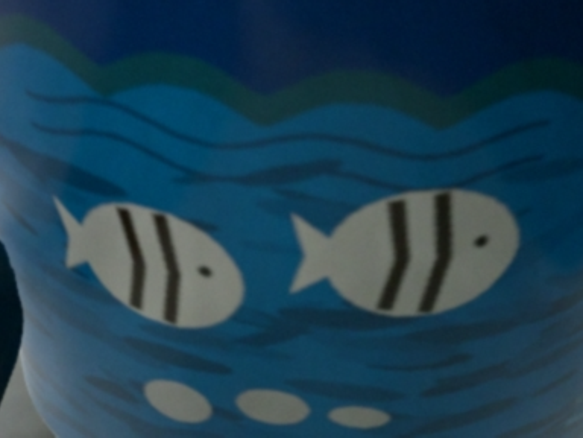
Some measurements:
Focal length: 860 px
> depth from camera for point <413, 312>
9.6 cm
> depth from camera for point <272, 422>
10.9 cm
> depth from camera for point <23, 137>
9.7 cm
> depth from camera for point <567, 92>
8.4 cm
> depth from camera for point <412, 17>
7.5 cm
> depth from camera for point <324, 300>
9.5 cm
